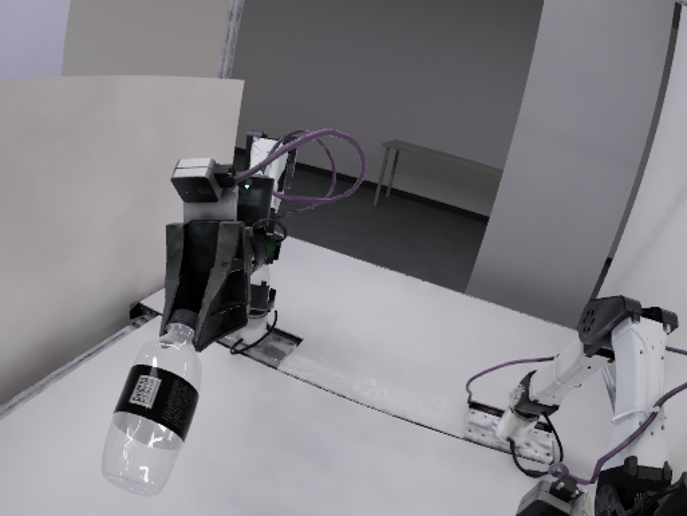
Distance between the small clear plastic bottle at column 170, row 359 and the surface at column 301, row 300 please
The straight-line distance between the small clear plastic bottle at column 170, row 359 and the surface at column 301, row 300 is 84.6 cm.

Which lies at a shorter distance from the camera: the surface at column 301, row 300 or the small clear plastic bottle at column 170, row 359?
Comparing the surface at column 301, row 300 with the small clear plastic bottle at column 170, row 359, the nearer to the camera is the small clear plastic bottle at column 170, row 359.

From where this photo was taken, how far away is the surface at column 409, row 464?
Measured from the camera, the surface at column 409, row 464 is 68.5 cm away.

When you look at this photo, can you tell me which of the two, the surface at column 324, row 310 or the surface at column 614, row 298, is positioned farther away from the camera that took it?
Of the pair the surface at column 324, row 310 and the surface at column 614, row 298, the one farther out is the surface at column 324, row 310.

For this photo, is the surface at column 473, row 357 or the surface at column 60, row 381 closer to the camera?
From the camera's viewpoint, the closer of the surface at column 473, row 357 and the surface at column 60, row 381 is the surface at column 60, row 381.

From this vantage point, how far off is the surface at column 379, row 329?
The image puts the surface at column 379, row 329 at a depth of 108.0 cm.

